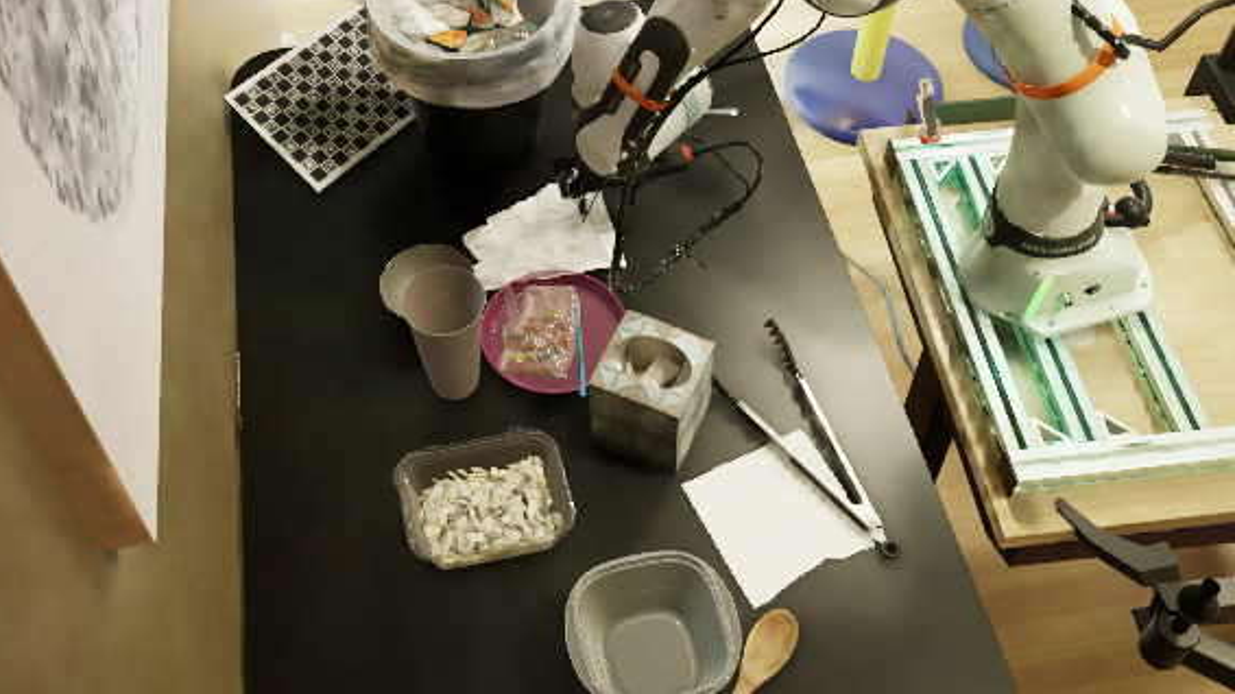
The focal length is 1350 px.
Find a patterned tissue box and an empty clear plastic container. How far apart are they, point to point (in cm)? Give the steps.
Patterned tissue box: pixel (660, 428), depth ~ 152.8 cm
Empty clear plastic container: pixel (640, 618), depth ~ 148.0 cm
Offset in the image plane ~ 20.1 cm
Depth offset = 152.8 - 148.0 = 4.8 cm
Total distance = sqrt(offset in the image plane**2 + depth offset**2) = sqrt(20.1**2 + 4.8**2) = 20.7 cm
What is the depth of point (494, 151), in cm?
186.7
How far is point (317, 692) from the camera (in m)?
1.440
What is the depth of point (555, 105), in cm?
199.5
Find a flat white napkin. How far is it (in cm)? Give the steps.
Location: (786, 520)
Opposite edges: (745, 456), (809, 569)
Apparent span = sqrt((809 - 745)**2 + (569 - 456)**2) = 130 px
Actual span ~ 15.2 cm
Distance from the camera = focal length * actual span / apparent span = 1350 * 15.2 / 130 = 157.8 cm
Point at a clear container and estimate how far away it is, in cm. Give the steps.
Location: (417, 479)
Opposite edges: (403, 517), (567, 480)
Apparent span = sqrt((567 - 403)**2 + (517 - 480)**2) = 168 px
Actual span ~ 18.7 cm
Distance from the camera = focal length * actual span / apparent span = 1350 * 18.7 / 168 = 150.3 cm
